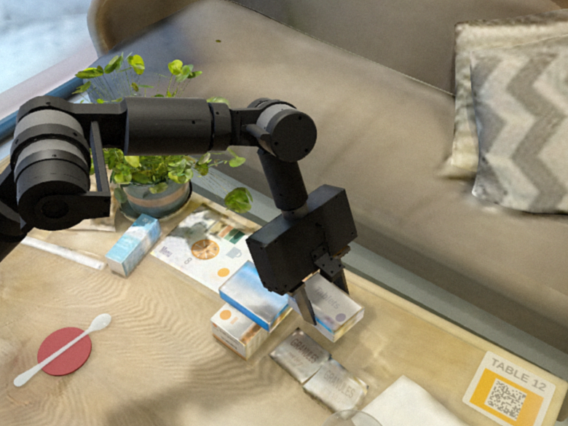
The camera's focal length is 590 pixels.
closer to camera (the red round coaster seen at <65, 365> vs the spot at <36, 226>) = spot at <36, 226>
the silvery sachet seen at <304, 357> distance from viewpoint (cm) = 93.3
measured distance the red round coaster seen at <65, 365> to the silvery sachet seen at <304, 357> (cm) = 38.3
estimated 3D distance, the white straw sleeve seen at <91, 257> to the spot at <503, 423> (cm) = 73.9
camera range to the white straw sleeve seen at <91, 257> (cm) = 108.0
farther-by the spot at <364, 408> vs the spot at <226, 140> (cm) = 20.5
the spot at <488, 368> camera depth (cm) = 91.9
